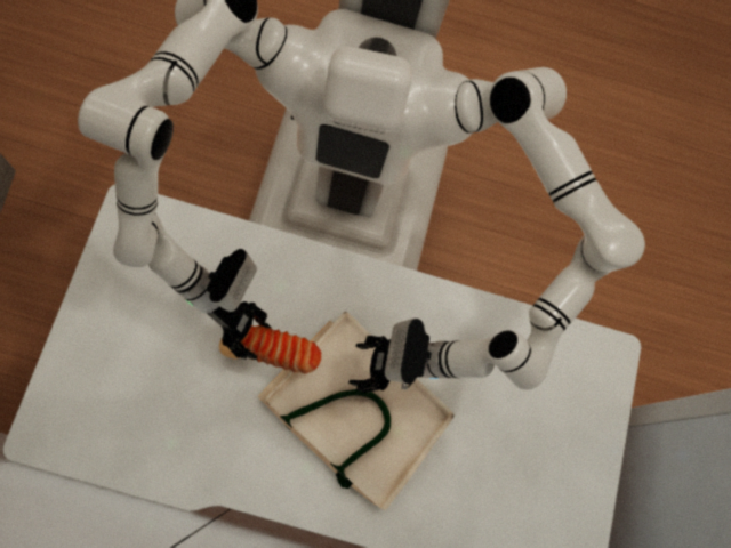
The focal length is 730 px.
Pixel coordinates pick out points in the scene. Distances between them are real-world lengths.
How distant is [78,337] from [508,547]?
958 millimetres

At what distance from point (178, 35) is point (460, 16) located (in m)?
1.846

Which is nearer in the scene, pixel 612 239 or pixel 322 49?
pixel 612 239

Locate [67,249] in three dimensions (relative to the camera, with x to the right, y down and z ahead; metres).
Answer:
(-0.918, -0.076, 2.262)

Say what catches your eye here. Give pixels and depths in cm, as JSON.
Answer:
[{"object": "orange ridged bread", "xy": [265, 345], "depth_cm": 133.6}, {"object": "cream handbag", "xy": [358, 393], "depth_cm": 144.7}]

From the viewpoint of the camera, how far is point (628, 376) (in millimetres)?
1579

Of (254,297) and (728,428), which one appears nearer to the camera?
(728,428)

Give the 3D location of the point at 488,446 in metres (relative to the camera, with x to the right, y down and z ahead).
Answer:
(0.252, 0.355, 1.506)

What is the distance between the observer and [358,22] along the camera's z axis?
1.160 meters

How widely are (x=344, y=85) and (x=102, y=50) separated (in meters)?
1.751

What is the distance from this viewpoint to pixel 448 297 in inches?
62.25

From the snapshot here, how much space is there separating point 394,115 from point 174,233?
703 millimetres

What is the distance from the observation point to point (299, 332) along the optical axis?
5.004ft

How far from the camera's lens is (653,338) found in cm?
239.7

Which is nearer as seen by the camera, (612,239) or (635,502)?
(612,239)

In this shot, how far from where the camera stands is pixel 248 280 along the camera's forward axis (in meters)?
1.176

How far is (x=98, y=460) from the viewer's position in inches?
55.76

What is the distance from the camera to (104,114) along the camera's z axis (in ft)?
3.037
